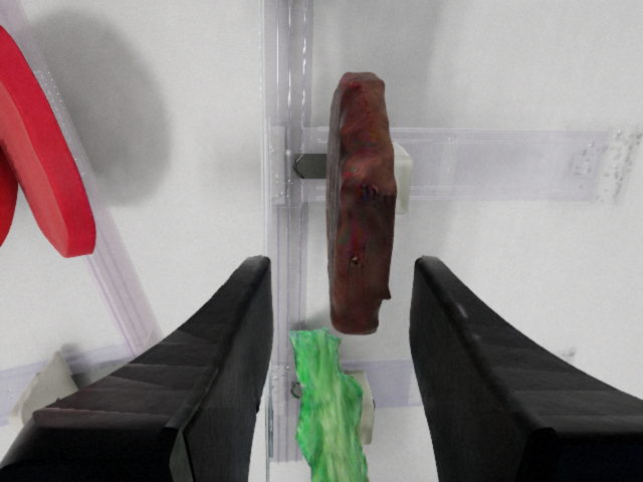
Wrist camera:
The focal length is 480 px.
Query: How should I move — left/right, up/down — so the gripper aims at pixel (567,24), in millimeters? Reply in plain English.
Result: Move the gripper 99 mm right and 51 mm up.
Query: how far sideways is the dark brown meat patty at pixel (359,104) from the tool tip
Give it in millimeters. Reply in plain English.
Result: 6 mm right, roughly.
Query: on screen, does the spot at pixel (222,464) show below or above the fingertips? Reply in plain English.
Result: The spot at pixel (222,464) appears below the fingertips in the photo.
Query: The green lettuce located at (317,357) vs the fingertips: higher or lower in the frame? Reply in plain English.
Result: In the frame, the green lettuce located at (317,357) appears lower than the fingertips.
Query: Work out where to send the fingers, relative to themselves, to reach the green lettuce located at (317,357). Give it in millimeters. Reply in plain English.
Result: Approximately 7 mm left, 97 mm down and 76 mm forward.
